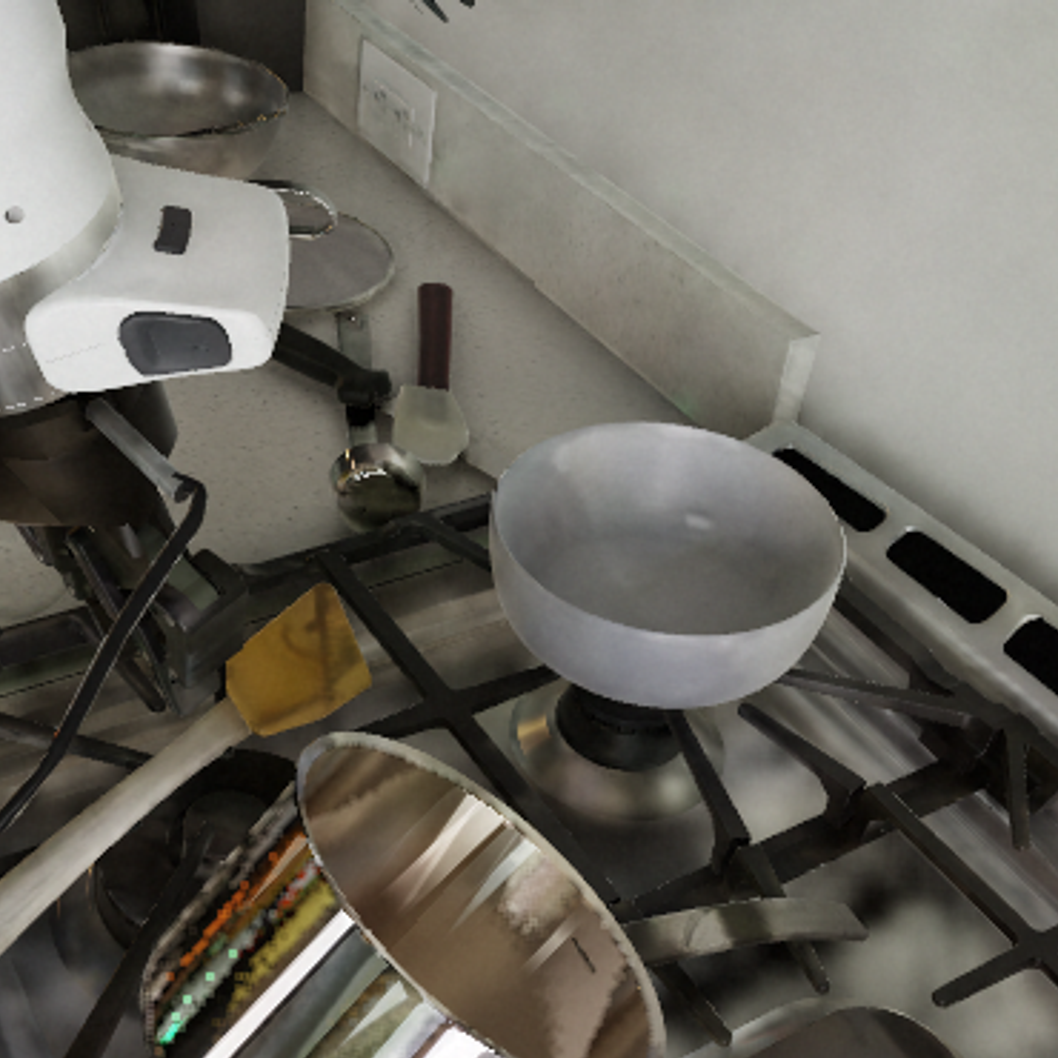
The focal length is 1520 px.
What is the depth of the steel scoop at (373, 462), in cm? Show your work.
Physical size: about 4.8 cm
Edge pixels: (328, 480), (405, 450)
Size in pixels = sqrt((405 - 328)^2 + (480 - 450)^2) = 83 px
Distance = focal length * physical size / size in pixels = 1520 * 4.8 / 83 = 87.9 cm
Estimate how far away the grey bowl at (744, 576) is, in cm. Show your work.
Physical size: about 17.8 cm
Edge pixels: (491, 566), (843, 566)
Size in pixels = 843 - 491 = 352 px
Distance = focal length * physical size / size in pixels = 1520 * 17.8 / 352 = 76.9 cm
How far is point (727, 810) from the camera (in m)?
0.697
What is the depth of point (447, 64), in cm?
123.8
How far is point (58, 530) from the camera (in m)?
0.541
